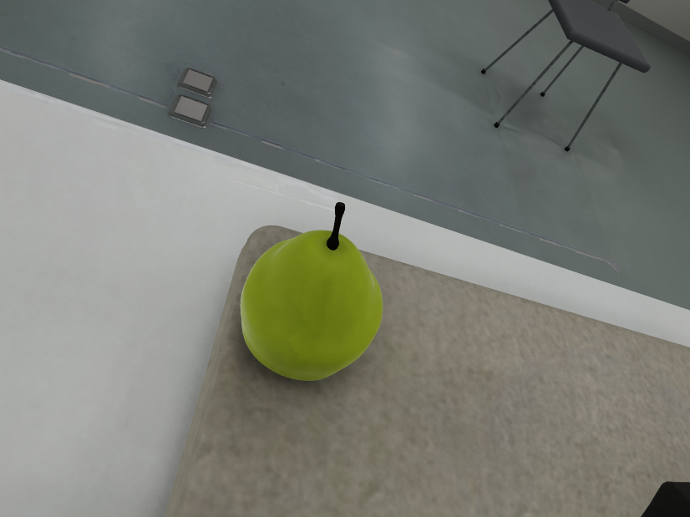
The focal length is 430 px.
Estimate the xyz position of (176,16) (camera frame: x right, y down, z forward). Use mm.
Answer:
(-619, -886, 1645)

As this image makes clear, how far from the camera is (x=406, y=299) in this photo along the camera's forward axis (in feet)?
0.919

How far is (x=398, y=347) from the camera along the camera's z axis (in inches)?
10.18

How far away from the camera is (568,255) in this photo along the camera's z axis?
1.751m

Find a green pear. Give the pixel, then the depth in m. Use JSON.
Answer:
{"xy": [298, 300], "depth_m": 0.182}

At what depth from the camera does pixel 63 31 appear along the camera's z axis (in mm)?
1404

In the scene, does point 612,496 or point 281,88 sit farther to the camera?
point 281,88

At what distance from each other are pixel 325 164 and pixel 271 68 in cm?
48.1

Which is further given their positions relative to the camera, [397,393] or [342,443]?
[397,393]

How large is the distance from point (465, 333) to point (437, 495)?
0.102 meters

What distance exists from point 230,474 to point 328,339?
0.076 metres

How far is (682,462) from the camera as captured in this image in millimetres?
292

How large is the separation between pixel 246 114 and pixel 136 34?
0.459m

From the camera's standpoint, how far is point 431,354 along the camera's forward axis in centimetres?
26.4

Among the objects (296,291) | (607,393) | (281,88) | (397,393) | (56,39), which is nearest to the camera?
(296,291)

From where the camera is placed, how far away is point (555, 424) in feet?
0.886

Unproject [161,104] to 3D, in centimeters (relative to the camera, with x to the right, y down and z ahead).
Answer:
(-57.5, -47.8, 138.9)

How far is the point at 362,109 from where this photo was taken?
1.758 meters
